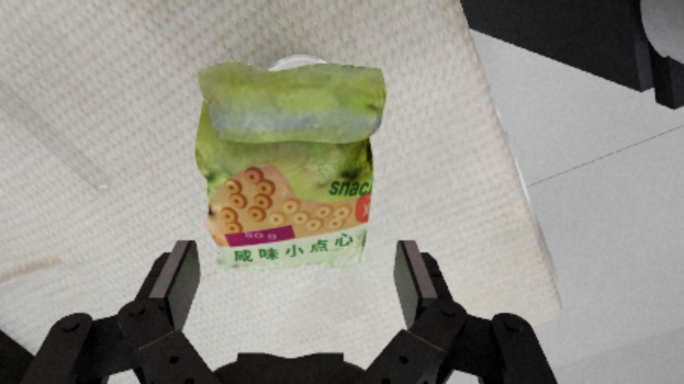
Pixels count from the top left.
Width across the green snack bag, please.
The green snack bag: about 3.5 in.

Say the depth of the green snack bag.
Roughly 8.4 in.

